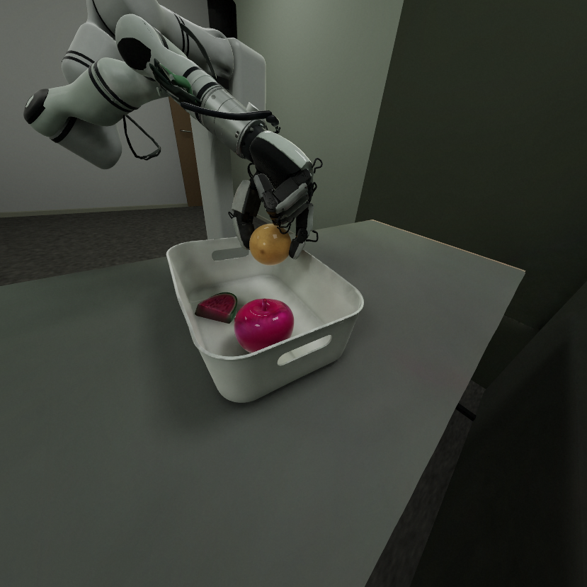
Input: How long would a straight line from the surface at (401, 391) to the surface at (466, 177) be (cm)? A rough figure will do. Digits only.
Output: 116
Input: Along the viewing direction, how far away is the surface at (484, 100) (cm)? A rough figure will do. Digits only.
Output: 82
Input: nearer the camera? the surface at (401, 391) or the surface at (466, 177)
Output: surface at (401, 391)
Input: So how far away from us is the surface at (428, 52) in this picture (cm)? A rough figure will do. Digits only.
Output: 91
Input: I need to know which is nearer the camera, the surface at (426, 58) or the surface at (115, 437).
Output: surface at (115, 437)
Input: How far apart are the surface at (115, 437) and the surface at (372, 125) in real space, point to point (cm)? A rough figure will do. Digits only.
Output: 226
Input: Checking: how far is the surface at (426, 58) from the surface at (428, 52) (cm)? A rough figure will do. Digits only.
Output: 2
